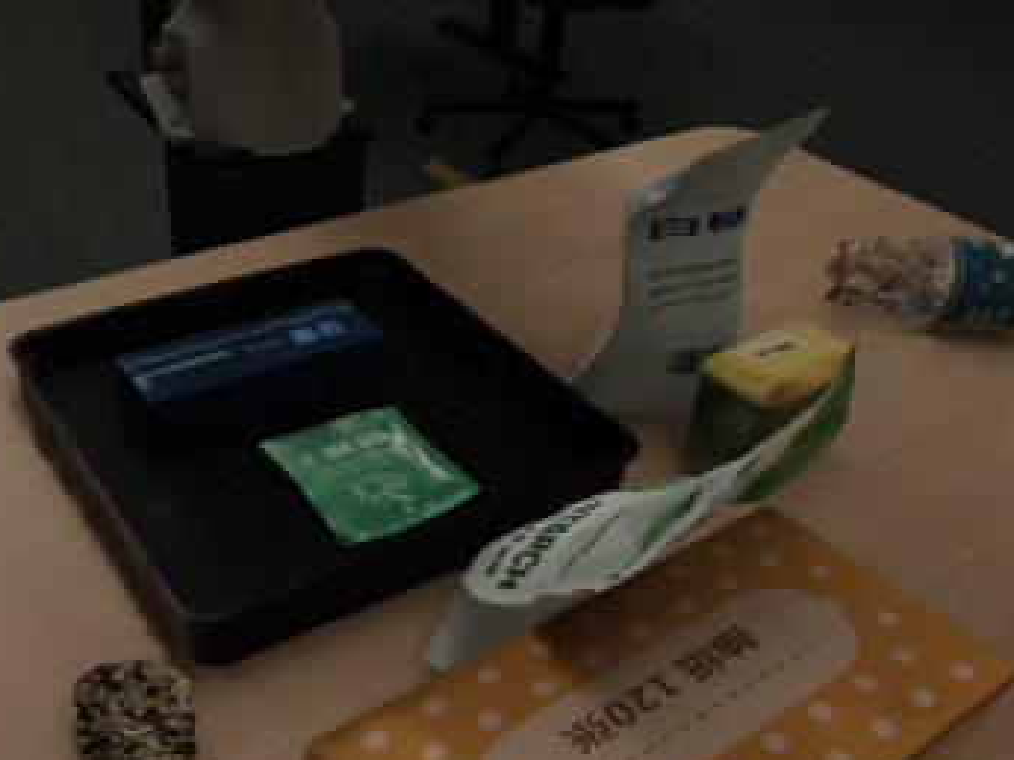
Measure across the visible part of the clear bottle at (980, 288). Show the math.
Actual size ≈ 6.1 cm
Endpoints: (977, 326), (984, 238)
Size in the image = √((984 − 977)² + (326 − 238)²) = 88 px
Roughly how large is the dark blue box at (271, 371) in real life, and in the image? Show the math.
Actual size ≈ 16.3 cm
Endpoints: (121, 412), (385, 340)
Size in the image = √((385 − 121)² + (412 − 340)²) = 274 px
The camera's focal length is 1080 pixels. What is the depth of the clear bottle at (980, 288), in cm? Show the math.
Distance from the camera = focal length × actual size / size in the image = 1080 × 6.1 / 88 = 74.9 cm
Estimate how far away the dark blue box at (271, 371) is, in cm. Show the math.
Distance from the camera = focal length × actual size / size in the image = 1080 × 16.3 / 274 = 64.2 cm
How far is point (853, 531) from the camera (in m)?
0.609
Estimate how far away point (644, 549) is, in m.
0.406
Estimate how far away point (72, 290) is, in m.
0.762
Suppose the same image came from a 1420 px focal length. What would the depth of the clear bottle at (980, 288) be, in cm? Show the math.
Distance from the camera = focal length × actual size / size in the image = 1420 × 6.1 / 88 = 98.4 cm
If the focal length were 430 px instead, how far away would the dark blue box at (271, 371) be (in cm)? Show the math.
Distance from the camera = focal length × actual size / size in the image = 430 × 16.3 / 274 = 25.6 cm
